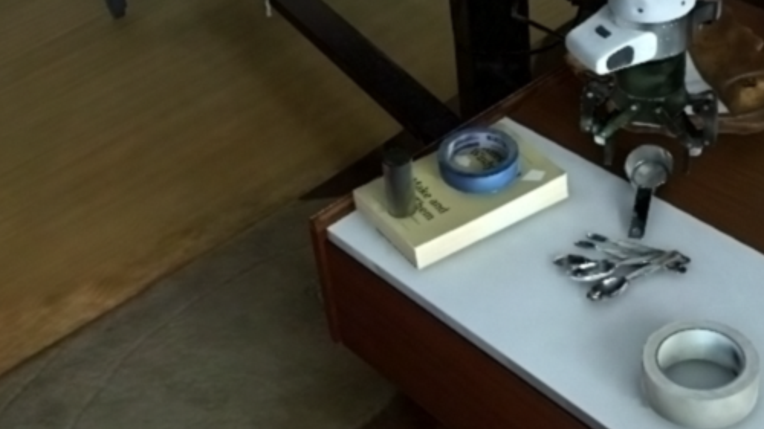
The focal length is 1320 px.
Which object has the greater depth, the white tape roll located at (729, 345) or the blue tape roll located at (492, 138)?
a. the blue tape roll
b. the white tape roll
a.
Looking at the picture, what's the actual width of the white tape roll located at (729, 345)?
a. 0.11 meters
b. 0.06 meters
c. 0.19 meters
a.
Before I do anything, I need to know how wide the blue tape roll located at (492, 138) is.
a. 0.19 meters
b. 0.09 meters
b.
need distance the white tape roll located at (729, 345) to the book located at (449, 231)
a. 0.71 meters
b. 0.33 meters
b.
